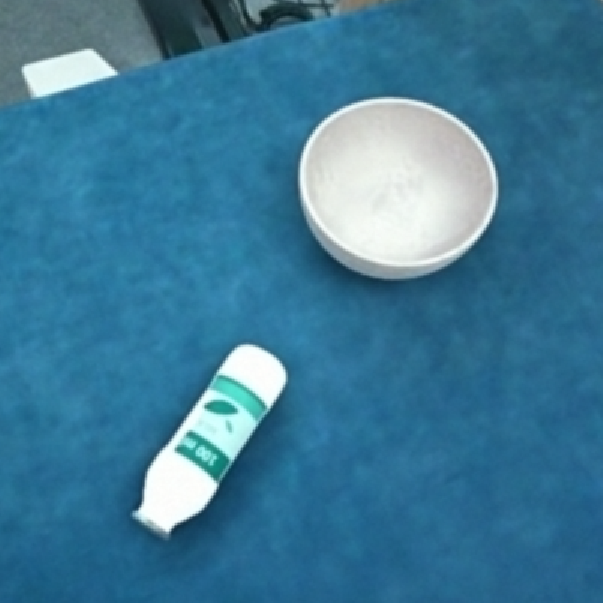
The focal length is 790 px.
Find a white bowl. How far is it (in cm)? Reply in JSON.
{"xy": [423, 171], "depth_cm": 52.1}
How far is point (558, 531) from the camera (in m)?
0.451
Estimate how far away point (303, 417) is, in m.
0.475
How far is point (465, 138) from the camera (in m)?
0.491
